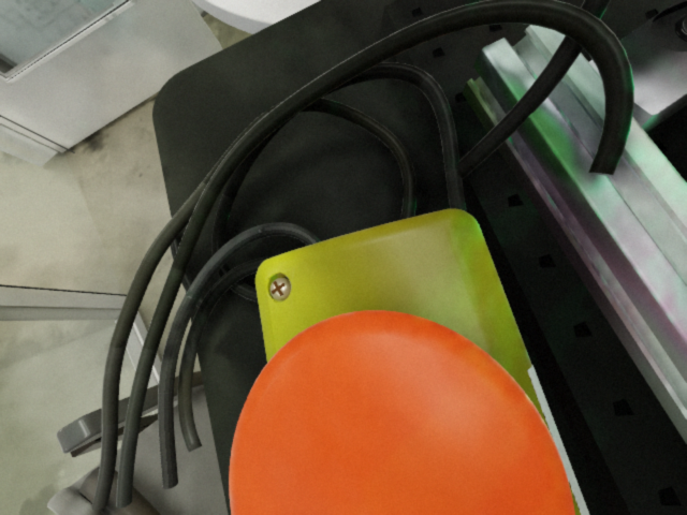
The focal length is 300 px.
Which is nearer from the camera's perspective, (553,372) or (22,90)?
(553,372)

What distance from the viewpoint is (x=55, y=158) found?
4.769 ft

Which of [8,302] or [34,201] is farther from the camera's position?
[34,201]

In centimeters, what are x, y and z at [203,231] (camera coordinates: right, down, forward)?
(-7.4, -1.4, 15.7)

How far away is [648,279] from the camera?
3.17 inches

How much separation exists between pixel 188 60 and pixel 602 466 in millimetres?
1716

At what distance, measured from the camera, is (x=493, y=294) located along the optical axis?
0.07 m

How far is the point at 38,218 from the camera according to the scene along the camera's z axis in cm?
139.9

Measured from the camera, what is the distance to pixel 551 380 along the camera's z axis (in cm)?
11.0

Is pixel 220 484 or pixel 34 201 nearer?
pixel 220 484

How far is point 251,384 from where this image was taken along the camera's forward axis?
0.14 meters

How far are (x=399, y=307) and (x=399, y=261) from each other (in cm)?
1.2

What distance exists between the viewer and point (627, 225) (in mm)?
84

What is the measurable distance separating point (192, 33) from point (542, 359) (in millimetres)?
1635

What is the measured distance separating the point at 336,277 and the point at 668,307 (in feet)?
0.29

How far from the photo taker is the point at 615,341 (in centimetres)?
10.0

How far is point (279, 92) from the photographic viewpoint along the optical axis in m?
0.16

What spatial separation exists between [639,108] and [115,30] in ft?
5.25

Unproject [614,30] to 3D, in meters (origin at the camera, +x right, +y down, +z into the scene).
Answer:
(0.110, -0.092, 0.120)

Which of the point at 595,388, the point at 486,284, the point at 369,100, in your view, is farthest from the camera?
the point at 369,100

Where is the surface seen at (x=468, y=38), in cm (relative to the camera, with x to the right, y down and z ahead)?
(5.6, -9.8, 13.3)

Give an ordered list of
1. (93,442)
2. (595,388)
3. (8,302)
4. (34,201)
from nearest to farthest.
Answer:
(595,388), (93,442), (8,302), (34,201)
